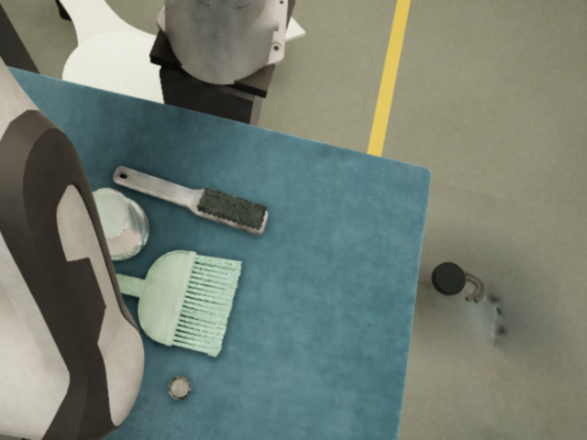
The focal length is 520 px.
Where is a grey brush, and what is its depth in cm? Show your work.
Position in the image: (257, 216)
Edges: (114, 171), (265, 221)
Apparent span = sqrt((265 - 114)^2 + (221 - 171)^2) = 159 px
True span ≈ 20.9 cm
Distance = focal length * true span / apparent span = 520 * 20.9 / 159 = 68.4 cm
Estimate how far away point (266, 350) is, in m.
0.654
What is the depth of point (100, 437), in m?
0.345
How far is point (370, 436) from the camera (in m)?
0.643
